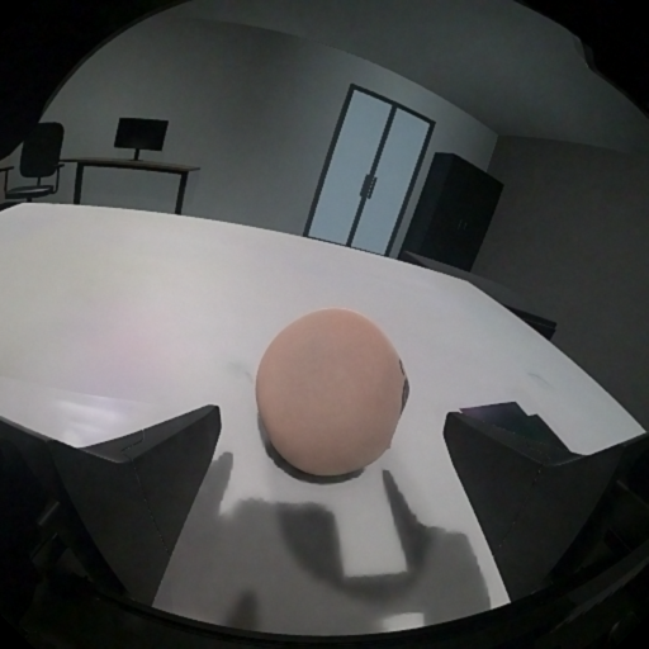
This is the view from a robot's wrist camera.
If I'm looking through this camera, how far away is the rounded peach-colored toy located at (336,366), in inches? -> 4.8 inches or so.
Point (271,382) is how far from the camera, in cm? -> Approximately 12.7 centimeters.
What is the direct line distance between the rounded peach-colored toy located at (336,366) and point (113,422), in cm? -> Looks like 12.8 centimeters.
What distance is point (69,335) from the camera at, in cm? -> I'd say 17.1 centimeters.
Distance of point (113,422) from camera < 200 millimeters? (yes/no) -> yes
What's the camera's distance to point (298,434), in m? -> 0.116 meters.
